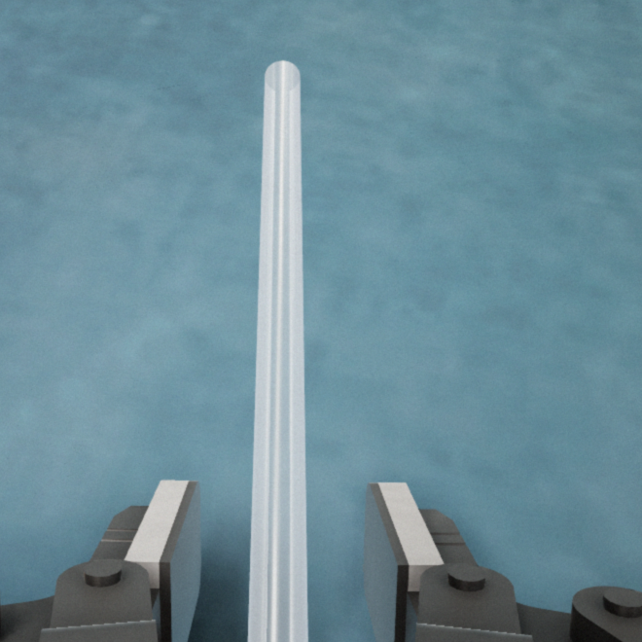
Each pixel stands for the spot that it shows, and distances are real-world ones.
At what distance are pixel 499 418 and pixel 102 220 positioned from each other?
0.117m

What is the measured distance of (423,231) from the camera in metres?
0.230

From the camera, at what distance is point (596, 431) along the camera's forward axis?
0.622ft

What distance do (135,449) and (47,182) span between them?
0.096 metres

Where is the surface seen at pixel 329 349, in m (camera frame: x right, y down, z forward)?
(0.002, 0.007, 0.202)

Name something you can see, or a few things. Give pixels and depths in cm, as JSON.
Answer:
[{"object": "clear straw", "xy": [279, 189], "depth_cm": 22.4}]

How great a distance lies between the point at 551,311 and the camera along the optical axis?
212mm

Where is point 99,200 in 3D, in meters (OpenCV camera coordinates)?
(-0.061, -0.033, 0.234)

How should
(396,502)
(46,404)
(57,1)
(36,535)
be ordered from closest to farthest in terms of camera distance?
(396,502)
(36,535)
(46,404)
(57,1)

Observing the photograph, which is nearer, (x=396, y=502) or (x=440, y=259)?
(x=396, y=502)

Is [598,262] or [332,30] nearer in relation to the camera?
[598,262]

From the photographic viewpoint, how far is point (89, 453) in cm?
18.1

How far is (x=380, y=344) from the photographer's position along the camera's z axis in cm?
20.4

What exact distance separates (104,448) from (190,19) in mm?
174

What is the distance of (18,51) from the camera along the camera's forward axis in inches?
11.08

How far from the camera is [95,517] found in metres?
0.171

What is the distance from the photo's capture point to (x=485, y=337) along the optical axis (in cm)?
20.6

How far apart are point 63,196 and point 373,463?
0.118 metres
